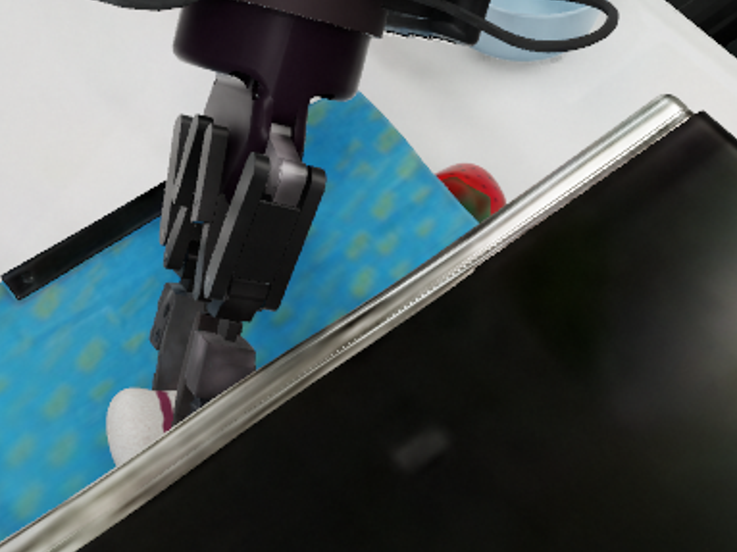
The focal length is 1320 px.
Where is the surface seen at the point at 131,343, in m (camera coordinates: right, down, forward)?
(-0.109, 0.031, 0.602)

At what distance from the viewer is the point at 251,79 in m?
0.491

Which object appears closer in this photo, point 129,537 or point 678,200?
point 129,537

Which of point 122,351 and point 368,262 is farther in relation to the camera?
point 368,262

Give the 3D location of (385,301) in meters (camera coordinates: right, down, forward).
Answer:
(0.006, 0.009, 0.466)

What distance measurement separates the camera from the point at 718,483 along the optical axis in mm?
445

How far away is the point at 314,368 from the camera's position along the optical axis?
45.0 cm

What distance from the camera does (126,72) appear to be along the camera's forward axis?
2.480 ft

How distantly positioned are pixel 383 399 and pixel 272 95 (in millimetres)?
121

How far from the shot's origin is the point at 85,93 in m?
0.745

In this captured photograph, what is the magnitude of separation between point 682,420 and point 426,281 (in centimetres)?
9.9

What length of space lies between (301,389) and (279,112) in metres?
0.107

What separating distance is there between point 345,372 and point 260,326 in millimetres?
174

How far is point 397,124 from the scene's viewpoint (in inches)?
29.80

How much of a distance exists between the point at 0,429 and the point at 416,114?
31.2cm

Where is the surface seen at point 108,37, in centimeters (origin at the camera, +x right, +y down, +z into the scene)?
(-15.2, -14.0, 76.8)

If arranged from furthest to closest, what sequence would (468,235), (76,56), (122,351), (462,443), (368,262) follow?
(76,56)
(368,262)
(122,351)
(468,235)
(462,443)

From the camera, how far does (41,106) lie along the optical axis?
73.7 centimetres

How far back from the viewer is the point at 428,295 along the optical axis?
47.0 centimetres

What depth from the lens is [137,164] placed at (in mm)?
723

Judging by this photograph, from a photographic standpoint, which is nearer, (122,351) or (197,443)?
(197,443)

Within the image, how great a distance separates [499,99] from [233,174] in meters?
0.315

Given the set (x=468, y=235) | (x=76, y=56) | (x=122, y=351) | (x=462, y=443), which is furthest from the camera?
(x=76, y=56)
